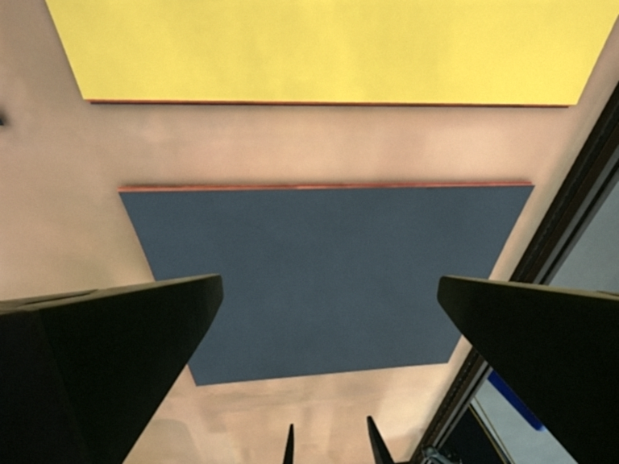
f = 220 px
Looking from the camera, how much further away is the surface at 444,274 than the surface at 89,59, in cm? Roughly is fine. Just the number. 9
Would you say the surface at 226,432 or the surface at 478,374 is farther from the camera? surface at 226,432
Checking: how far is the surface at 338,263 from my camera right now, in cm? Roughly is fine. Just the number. 19
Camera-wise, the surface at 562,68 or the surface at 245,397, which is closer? surface at 562,68
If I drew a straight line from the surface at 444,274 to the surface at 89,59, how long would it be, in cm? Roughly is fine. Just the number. 29
